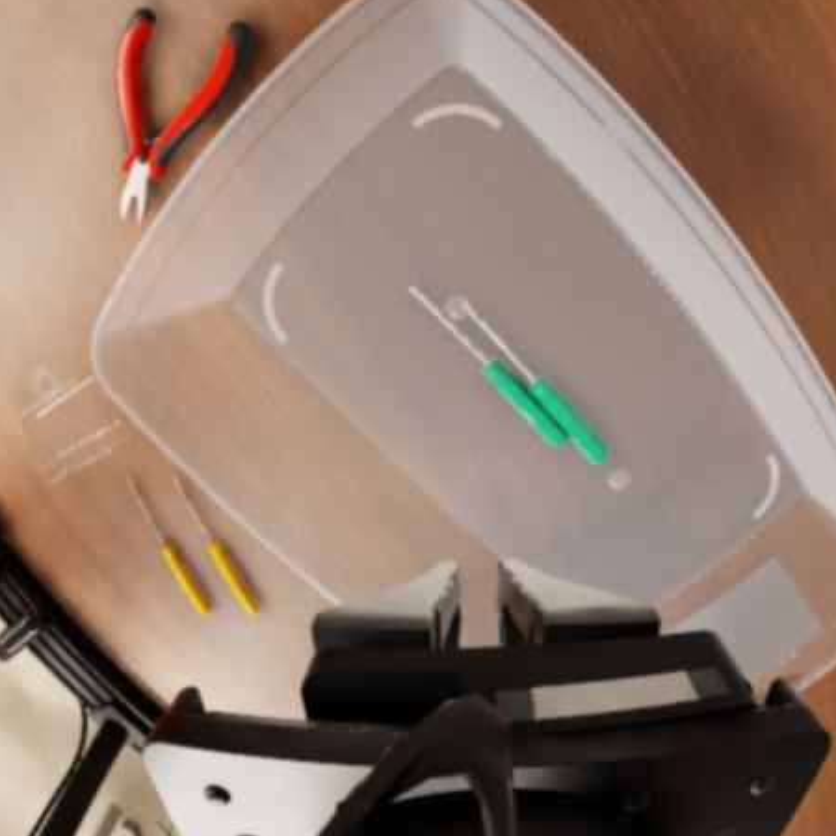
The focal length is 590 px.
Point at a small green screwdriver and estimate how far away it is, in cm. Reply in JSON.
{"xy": [513, 383], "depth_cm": 26.7}
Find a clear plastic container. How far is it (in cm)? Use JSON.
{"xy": [387, 430], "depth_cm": 28.7}
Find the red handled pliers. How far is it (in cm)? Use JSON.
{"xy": [136, 145], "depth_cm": 22.0}
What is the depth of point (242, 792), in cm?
7.0
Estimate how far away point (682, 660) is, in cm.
8.4
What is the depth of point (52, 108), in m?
0.217
